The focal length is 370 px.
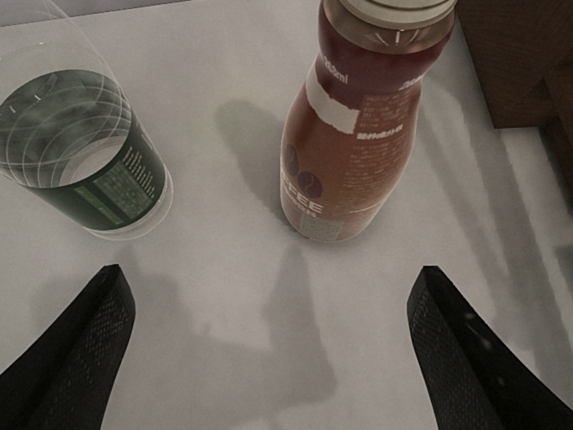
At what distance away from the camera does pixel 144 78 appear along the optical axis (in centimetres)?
26.9

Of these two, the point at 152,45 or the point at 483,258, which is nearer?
the point at 483,258

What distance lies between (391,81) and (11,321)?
0.231 metres

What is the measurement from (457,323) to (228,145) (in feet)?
0.629

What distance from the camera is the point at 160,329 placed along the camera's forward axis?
20.4 cm

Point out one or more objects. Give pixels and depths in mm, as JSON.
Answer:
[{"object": "brown drink bottle", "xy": [360, 48], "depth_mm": 99}]

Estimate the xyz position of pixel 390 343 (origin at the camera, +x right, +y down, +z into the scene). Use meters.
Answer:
(0.057, 0.071, 0.205)

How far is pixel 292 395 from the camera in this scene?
19.4 centimetres

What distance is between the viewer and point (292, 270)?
0.219 meters

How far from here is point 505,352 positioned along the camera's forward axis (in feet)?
0.283

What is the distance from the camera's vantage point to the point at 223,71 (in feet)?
0.893

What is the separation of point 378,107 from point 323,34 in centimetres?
2.9

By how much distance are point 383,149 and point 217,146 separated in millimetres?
141

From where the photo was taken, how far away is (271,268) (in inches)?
8.62

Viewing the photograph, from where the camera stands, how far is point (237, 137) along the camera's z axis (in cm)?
25.2

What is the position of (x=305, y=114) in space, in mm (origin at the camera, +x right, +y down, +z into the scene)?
(7, -37, 138)

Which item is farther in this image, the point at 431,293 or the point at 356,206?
the point at 356,206
